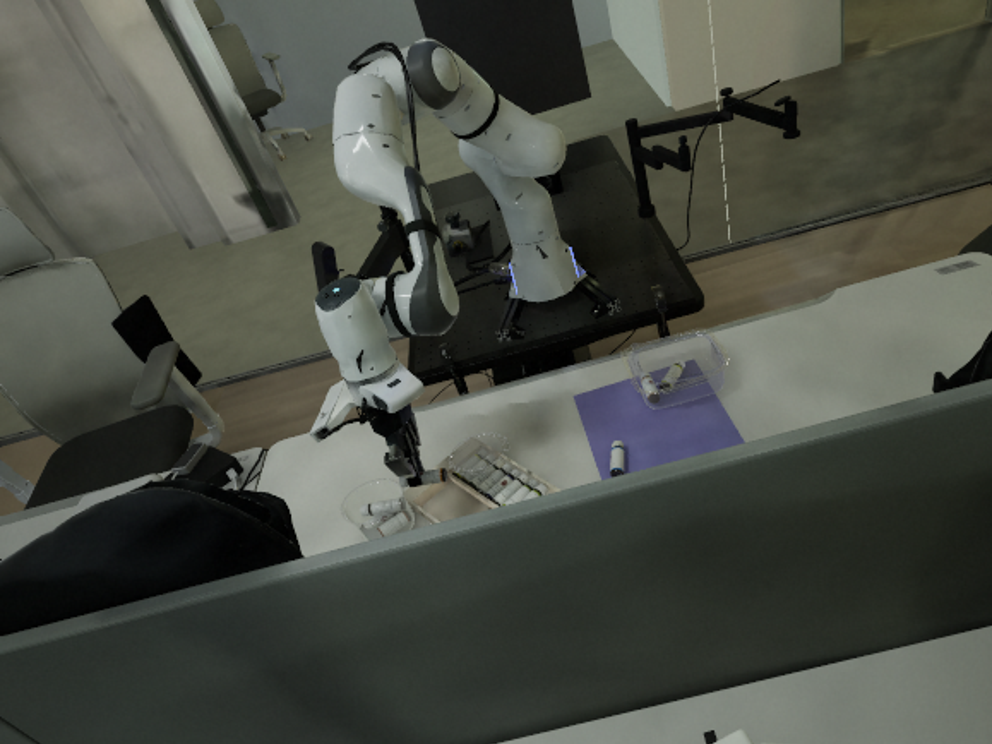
Compared to 0.1 m, is the clear plastic container at x=669, y=362 wider? Return a boolean. True
Say the depth of the clear plastic container at x=669, y=362. Roughly 1.38 m.
